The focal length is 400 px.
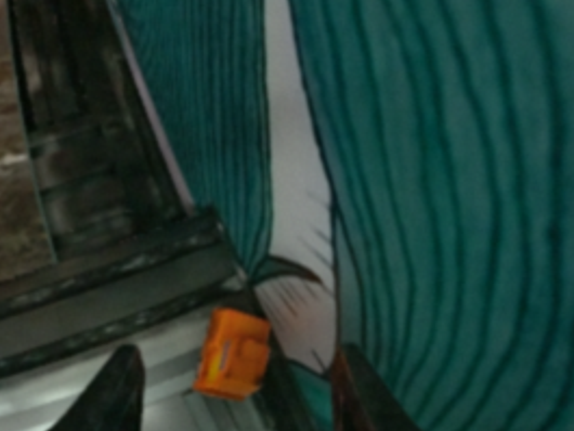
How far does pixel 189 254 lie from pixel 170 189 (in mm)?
71

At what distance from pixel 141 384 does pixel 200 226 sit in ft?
0.439

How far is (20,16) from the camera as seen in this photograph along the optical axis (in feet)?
0.728

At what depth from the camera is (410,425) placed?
7.0 cm

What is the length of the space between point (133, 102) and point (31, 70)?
0.082m

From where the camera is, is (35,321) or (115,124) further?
(115,124)

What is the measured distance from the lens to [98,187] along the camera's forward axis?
0.221m

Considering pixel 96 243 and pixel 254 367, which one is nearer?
pixel 254 367

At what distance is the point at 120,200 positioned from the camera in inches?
8.82

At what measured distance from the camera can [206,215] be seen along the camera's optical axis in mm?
227

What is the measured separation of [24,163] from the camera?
19.3 centimetres

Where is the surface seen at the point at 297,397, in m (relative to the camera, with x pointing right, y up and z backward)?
(0.008, -0.105, -0.217)

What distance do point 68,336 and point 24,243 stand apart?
56mm

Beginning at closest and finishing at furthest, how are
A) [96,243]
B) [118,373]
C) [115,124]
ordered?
1. [118,373]
2. [96,243]
3. [115,124]

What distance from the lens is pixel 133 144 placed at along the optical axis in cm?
27.7

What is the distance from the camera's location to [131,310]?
0.649ft

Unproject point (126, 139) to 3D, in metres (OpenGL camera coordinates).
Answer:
(-0.114, 0.054, -0.267)
